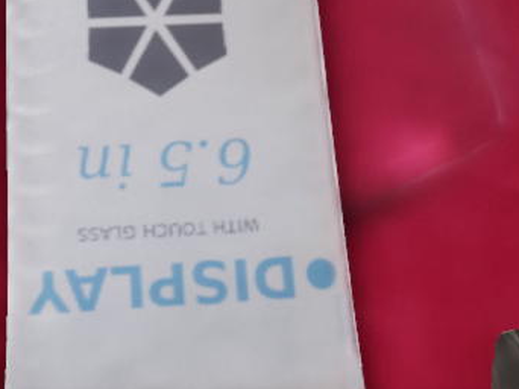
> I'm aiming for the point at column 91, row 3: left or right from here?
left
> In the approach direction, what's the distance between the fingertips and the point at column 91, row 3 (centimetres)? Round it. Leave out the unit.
7
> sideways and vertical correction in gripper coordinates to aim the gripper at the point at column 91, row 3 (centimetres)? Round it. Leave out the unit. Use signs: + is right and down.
(-4, -4)
